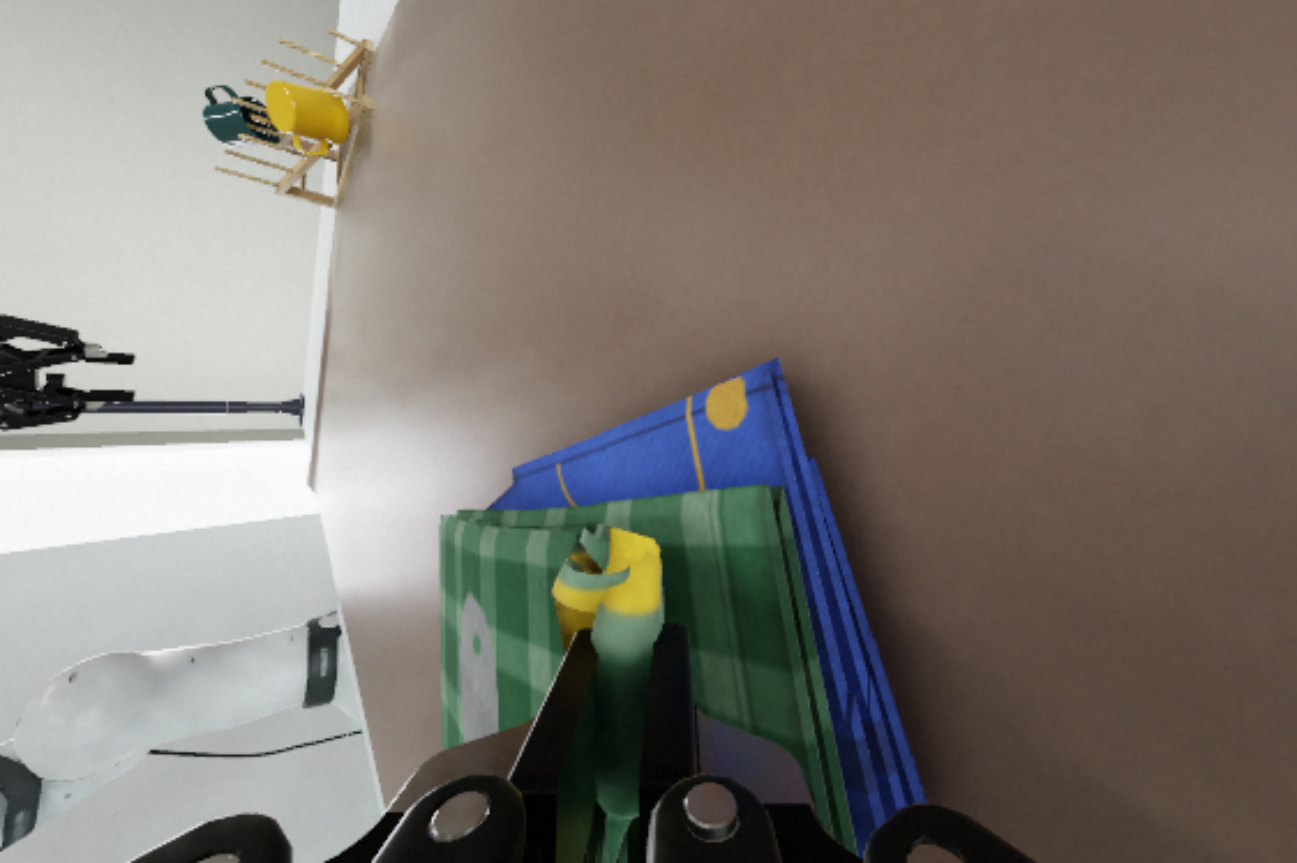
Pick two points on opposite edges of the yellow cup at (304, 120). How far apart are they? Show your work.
True size ≈ 9.0 cm
Opposite edges: (299, 152), (311, 88)
Apparent size = √((311 − 299)² + (152 − 88)²) = 65 px
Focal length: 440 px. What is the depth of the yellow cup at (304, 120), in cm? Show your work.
Depth = focal length × true size / apparent size = 440 × 9.0 / 65 = 60.9 cm
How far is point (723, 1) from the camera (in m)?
0.161
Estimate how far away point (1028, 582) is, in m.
0.091
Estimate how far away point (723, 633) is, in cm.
11.2
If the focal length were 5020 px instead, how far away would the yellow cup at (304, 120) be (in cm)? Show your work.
Depth = focal length × true size / apparent size = 5020 × 9.0 / 65 = 695.1 cm
